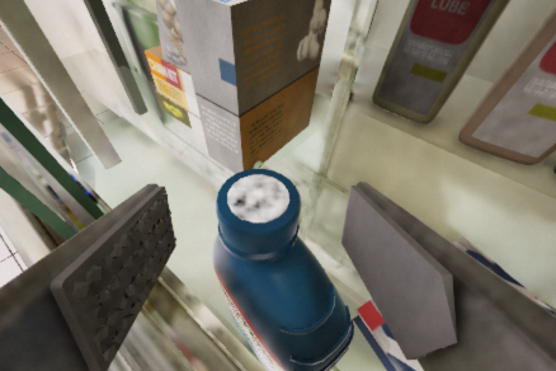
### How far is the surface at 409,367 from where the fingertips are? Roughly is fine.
It measures 24cm.

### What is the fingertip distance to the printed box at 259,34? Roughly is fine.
Estimated at 27cm.

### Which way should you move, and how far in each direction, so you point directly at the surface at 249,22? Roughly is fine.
The offset is 1cm left and 11cm up.

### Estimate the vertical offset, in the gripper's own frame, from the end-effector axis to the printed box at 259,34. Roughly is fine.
Go 10cm up.

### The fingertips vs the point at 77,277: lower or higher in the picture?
The fingertips are higher in the picture.

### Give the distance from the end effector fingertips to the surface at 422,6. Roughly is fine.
40cm from the fingertips.

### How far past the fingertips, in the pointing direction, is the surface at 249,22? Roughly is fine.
Approximately 23cm.

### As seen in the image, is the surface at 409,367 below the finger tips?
Yes.

